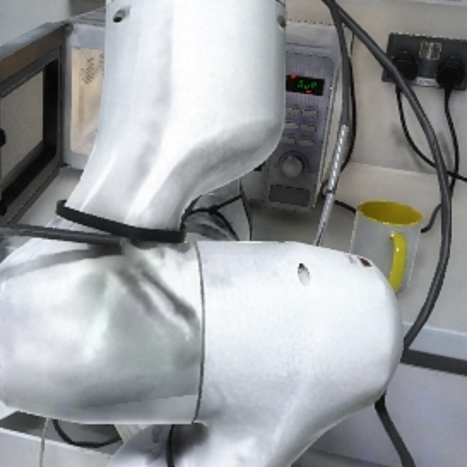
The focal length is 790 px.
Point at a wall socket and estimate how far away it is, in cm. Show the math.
Location: (399, 43)
Endpoints: (427, 86), (432, 36)
Span in pixels = √((432 - 427)² + (86 - 36)²) = 50 px
True span ≈ 8.6 cm
Depth = focal length · true span / span in pixels = 790 · 8.6 / 50 = 135.9 cm
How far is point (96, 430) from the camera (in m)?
1.033
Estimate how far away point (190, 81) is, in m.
0.431
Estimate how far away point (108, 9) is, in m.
0.468
